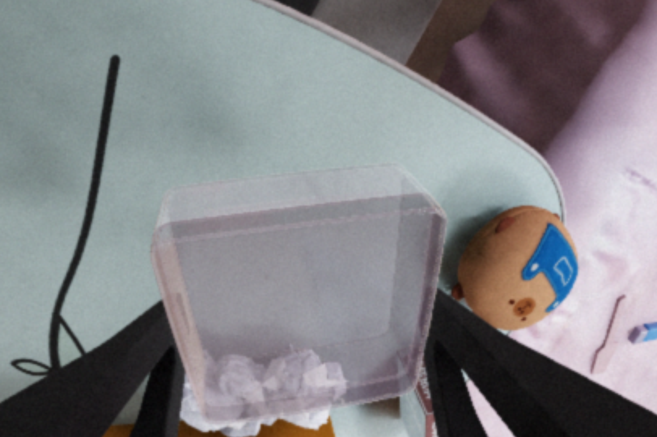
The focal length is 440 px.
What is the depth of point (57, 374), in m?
0.067
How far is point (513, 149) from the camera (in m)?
0.158
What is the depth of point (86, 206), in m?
0.140
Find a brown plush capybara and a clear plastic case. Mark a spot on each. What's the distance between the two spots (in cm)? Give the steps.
Brown plush capybara: pixel (529, 269), depth ~ 15.0 cm
Clear plastic case: pixel (345, 243), depth ~ 9.1 cm
Difference in the image plane ~ 7.6 cm
Depth difference = 15.0 - 9.1 = 5.9 cm
Straight-line distance = sqrt(difference in the image plane**2 + depth difference**2) = sqrt(7.6**2 + 5.9**2) = 9.6 cm
